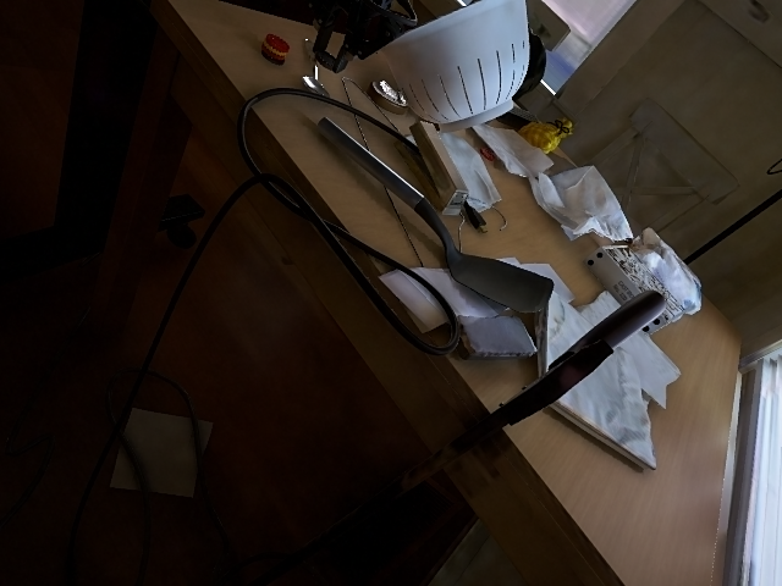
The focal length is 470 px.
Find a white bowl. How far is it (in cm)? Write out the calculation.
Position in the image: (495, 32)
Opposite edges: (447, 13), (492, 118)
Size in pixels = sqrt((492 - 447)**2 + (118 - 13)**2) = 114 px
Physical size ~ 16.8 cm
Depth = focal length * physical size / size in pixels = 470 * 16.8 / 114 = 69.3 cm
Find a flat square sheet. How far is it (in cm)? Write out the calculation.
Position in the image: (165, 468)
Opposite edges: (155, 491), (166, 414)
Size in pixels = sqrt((166 - 155)**2 + (491 - 414)**2) = 78 px
Physical size ~ 15.9 cm
Depth = focal length * physical size / size in pixels = 470 * 15.9 / 78 = 95.8 cm
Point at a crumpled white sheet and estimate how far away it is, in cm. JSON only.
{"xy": [585, 198], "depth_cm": 86.5}
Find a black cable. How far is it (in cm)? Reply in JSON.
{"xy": [70, 564], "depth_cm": 77.3}
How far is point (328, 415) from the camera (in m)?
1.233
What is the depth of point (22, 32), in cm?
149.2
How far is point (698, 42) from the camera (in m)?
1.594
